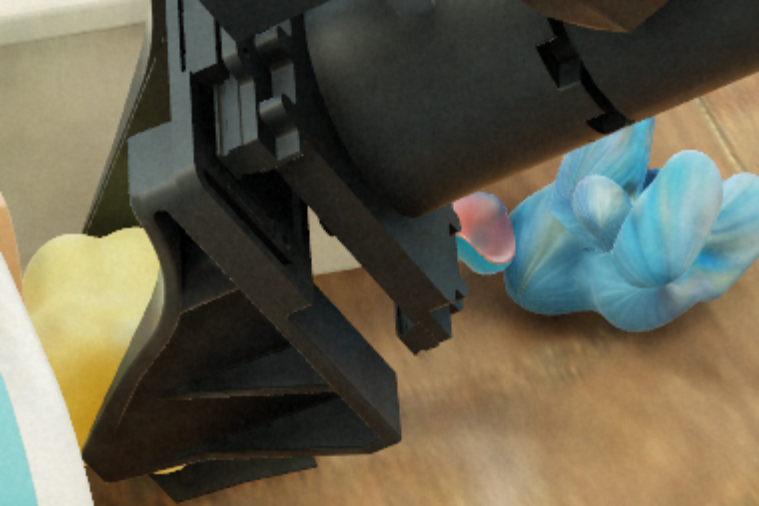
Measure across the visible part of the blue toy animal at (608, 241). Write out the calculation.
Actual span ~ 6.9 cm
Edges: (505, 286), (758, 177)
Span in the image = sqrt((758 - 505)**2 + (286 - 177)**2) = 275 px
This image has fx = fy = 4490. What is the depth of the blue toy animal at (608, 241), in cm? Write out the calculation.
Distance from the camera = focal length * actual span / span in the image = 4490 * 6.9 / 275 = 112.7 cm
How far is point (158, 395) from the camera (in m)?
1.023
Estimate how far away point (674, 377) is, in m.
1.124
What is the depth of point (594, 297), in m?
1.120
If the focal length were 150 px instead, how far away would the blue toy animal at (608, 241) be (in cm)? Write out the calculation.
Distance from the camera = focal length * actual span / span in the image = 150 * 6.9 / 275 = 3.8 cm
